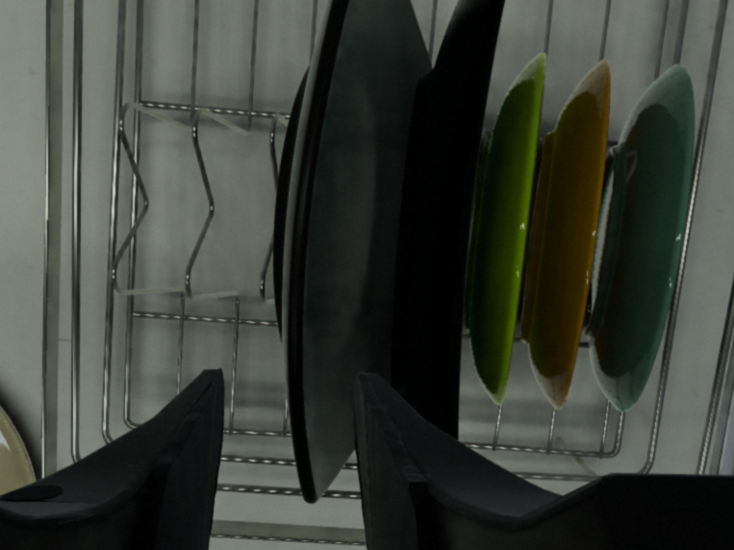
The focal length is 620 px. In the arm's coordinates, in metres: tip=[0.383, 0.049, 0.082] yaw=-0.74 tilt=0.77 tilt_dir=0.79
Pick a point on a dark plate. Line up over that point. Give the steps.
Dark plate: at (468, 39)
Spot straight below the gripper: (290, 353)
Offset right in the picture ≈ 0.046 m
Offset up in the picture ≈ 0.081 m
Picture right, in the arm's axes = (cos(yaw), sin(yaw)) = (cos(-0.74), sin(-0.74)) = (0.738, -0.674)
Picture up, in the arm's axes = (-sin(yaw), cos(yaw)) = (0.674, 0.738)
Move = offset right · picture right + offset up · picture up = 0.046 · (0.738, -0.674) + 0.081 · (0.674, 0.738) = (0.089, 0.029) m
Goal = tip + move = (0.383, 0.049) + (0.089, 0.029) = (0.472, 0.078) m
Distance to move = √(0.089² + 0.029²) = 0.094 m
Lined up already (within 0.02 m)? 0.094 ≥ 0.02, so no
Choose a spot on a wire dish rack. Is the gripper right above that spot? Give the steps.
Wire dish rack: at (180, 316)
Spot straight below the gripper: (290, 353)
Offset right in the picture ≈ -0.055 m
Offset up in the picture ≈ -0.010 m (measured parallel to the ground, though from here the point appears above the landing spot)
Picture right, in the arm's axes = (cos(yaw), sin(yaw)) = (cos(-0.74), sin(-0.74)) = (0.738, -0.674)
Picture up, in the arm's axes = (-sin(yaw), cos(yaw)) = (0.674, 0.738)
Move = offset right · picture right + offset up · picture up = -0.055 · (0.738, -0.674) + (-0.010) · (0.674, 0.738) = (-0.047, 0.030) m
Goal = tip + move = (0.383, 0.049) + (-0.047, 0.030) = (0.336, 0.079) m
Distance to move = √((-0.047)² + 0.030²) = 0.056 m
Lined up (within 0.02 m)? 0.056 ≥ 0.02, so no
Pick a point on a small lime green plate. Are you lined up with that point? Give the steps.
Small lime green plate: at (493, 265)
Spot straight below the gripper: (290, 353)
Offset right in the picture ≈ 0.075 m
Offset up in the picture ≈ 0.022 m
Picture right, in the arm's axes = (cos(yaw), sin(yaw)) = (cos(-0.74), sin(-0.74)) = (0.738, -0.674)
Picture up, in the arm's axes = (-sin(yaw), cos(yaw)) = (0.674, 0.738)
Move = offset right · picture right + offset up · picture up = 0.075 · (0.738, -0.674) + 0.022 · (0.674, 0.738) = (0.070, -0.034) m
Goal = tip + move = (0.383, 0.049) + (0.070, -0.034) = (0.453, 0.015) m
Distance to move = √(0.070² + (-0.034)²) = 0.078 m
Lined up (within 0.02 m)? 0.078 ≥ 0.02, so no
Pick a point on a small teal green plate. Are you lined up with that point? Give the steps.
Small teal green plate: at (645, 183)
Spot straight below the gripper: (290, 353)
Offset right in the picture ≈ 0.133 m
Offset up in the picture ≈ 0.053 m
Picture right, in the arm's axes = (cos(yaw), sin(yaw)) = (cos(-0.74), sin(-0.74)) = (0.738, -0.674)
Picture up, in the arm's axes = (-sin(yaw), cos(yaw)) = (0.674, 0.738)
Move = offset right · picture right + offset up · picture up = 0.133 · (0.738, -0.674) + 0.053 · (0.674, 0.738) = (0.134, -0.051) m
Goal = tip + move = (0.383, 0.049) + (0.134, -0.051) = (0.517, -0.002) m
Distance to move = √(0.134² + (-0.051)²) = 0.143 m
Lined up (within 0.02 m)? 0.143 ≥ 0.02, so no
